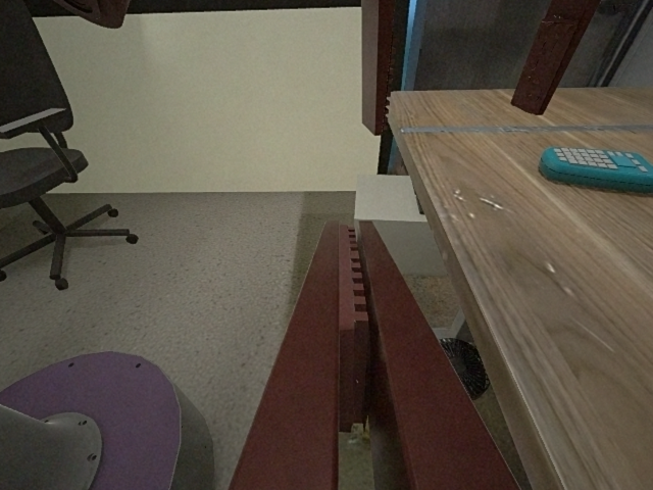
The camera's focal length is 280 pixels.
hand move to the surface at x=586, y=348 - 135 mm to the right, 78 mm down, 57 mm forward.
up/down move to align with the surface at x=519, y=429 (tool frame) - 103 mm down.
the teal handheld gadget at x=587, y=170 distance along gripper axis - 216 mm.
the surface at x=524, y=170 separation from fingertips - 323 mm.
the surface at x=519, y=429 forward separation from fingertips along the approach axis - 27 mm.
the teal handheld gadget left/right of gripper - Right.
